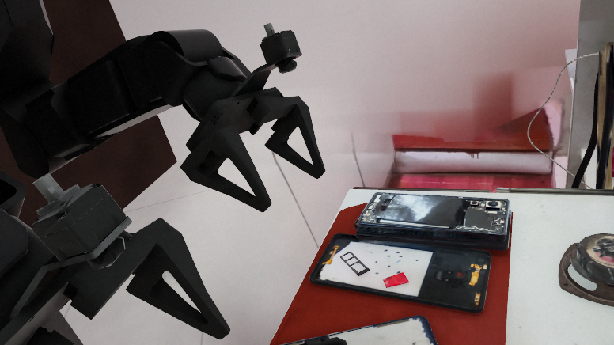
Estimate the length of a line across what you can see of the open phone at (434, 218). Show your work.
Physical size ≈ 16.7 cm
Edges: (361, 213), (510, 225)
Apparent size = √((510 − 361)² + (225 − 213)²) = 149 px
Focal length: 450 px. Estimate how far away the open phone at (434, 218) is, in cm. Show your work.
Depth = focal length × physical size / apparent size = 450 × 16.7 / 149 = 50.4 cm
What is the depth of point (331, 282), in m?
0.49
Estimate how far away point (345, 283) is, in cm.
48.3
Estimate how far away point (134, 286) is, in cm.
31.1
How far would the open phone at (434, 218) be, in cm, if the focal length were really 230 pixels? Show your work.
Depth = focal length × physical size / apparent size = 230 × 16.7 / 149 = 25.8 cm
